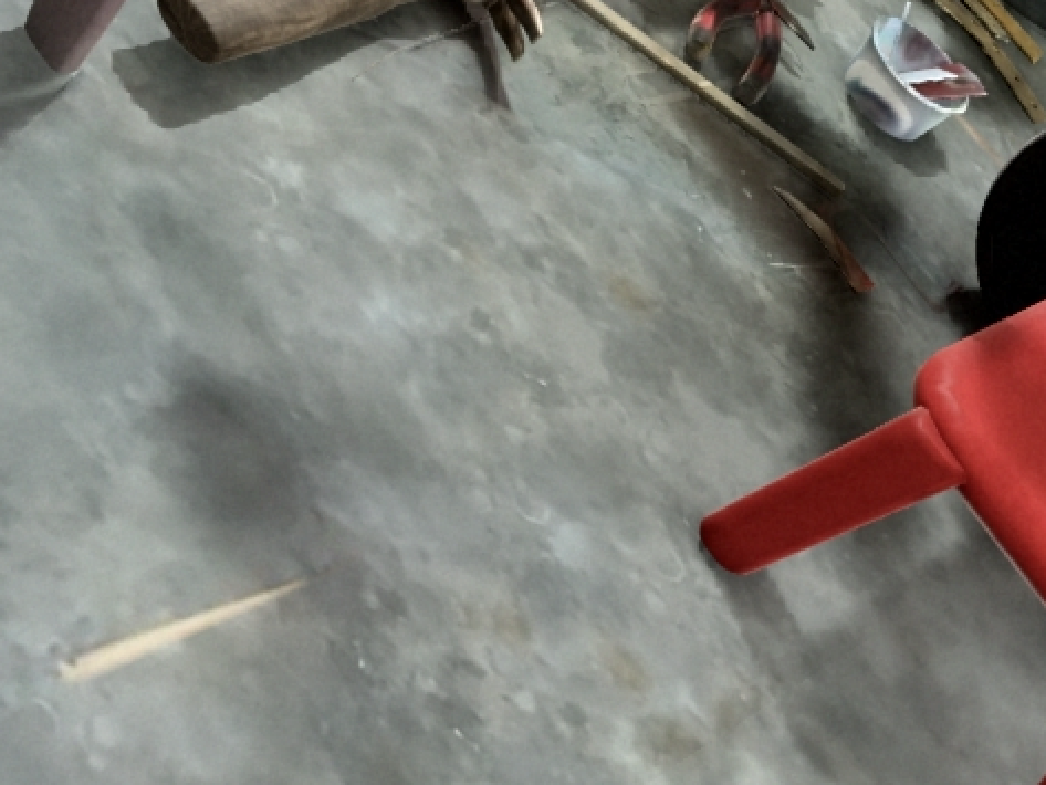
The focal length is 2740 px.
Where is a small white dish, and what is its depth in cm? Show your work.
Pixel: (914, 118)
Edges: (870, 35), (933, 125)
Apparent size = √((933 − 870)² + (125 − 35)²) = 110 px
Physical size ≈ 7.5 cm
Depth = focal length × physical size ÷ apparent size = 2740 × 7.5 ÷ 110 = 186.8 cm
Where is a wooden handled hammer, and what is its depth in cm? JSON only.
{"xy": [239, 16], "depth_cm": 139.9}
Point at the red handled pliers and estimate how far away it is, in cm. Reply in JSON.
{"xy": [710, 25], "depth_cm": 178.1}
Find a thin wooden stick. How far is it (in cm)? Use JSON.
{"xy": [715, 93], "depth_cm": 174.7}
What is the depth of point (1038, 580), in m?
1.38
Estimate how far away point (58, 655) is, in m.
1.11
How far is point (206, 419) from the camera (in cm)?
125.8
